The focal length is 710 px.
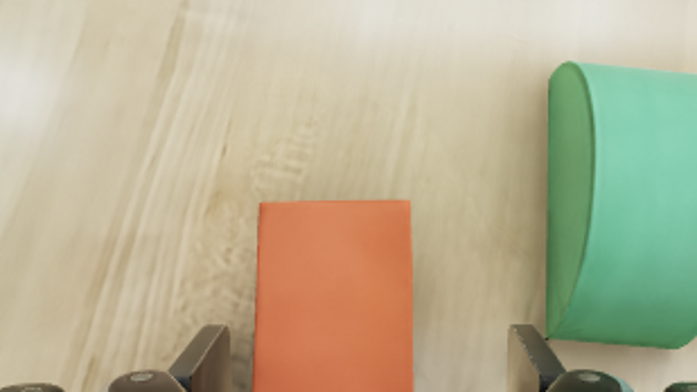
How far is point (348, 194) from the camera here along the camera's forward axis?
0.684 feet

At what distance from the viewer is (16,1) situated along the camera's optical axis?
0.229 metres

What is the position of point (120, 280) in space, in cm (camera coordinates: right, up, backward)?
(-6.4, -2.4, -20.1)

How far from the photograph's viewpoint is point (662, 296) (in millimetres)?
172

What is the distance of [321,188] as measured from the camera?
8.24 inches

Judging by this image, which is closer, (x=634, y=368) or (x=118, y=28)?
(x=634, y=368)

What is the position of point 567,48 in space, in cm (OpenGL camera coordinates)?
(6.9, 4.6, -22.3)

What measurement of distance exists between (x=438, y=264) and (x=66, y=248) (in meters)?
0.106

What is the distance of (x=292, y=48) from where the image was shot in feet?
0.733

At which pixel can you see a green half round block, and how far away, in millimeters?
[657, 149], 168 millimeters

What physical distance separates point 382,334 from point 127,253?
85 millimetres

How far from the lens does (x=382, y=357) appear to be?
0.156 meters

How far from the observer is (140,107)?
21.8 centimetres

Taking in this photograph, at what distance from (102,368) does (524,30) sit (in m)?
0.161

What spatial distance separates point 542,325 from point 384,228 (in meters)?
0.063

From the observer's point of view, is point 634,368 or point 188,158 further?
point 188,158

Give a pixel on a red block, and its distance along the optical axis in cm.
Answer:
[346, 298], 16.0 cm

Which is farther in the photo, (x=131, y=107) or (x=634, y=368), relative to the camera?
(x=131, y=107)

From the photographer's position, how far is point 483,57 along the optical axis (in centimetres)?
22.2
